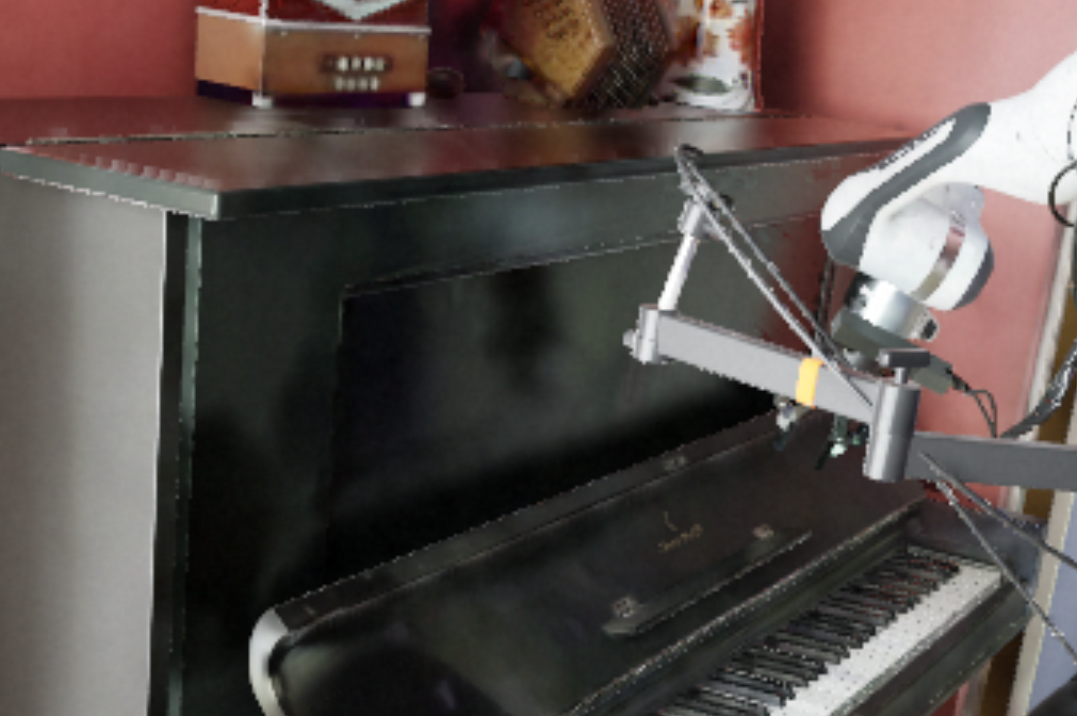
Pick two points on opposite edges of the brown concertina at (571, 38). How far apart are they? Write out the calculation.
Real size: about 24.4 cm
Opposite edges: (479, 28), (677, 51)
Size in pixels = sqrt((677 - 479)^2 + (51 - 28)^2) = 199 px
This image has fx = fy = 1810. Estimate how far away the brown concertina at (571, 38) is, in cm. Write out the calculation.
Distance from the camera = focal length * real size / size in pixels = 1810 * 24.4 / 199 = 221.9 cm
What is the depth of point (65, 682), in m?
1.42
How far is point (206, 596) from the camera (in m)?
1.40
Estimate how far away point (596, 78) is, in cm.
216.9
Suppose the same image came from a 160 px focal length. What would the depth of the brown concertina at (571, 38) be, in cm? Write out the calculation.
Distance from the camera = focal length * real size / size in pixels = 160 * 24.4 / 199 = 19.6 cm
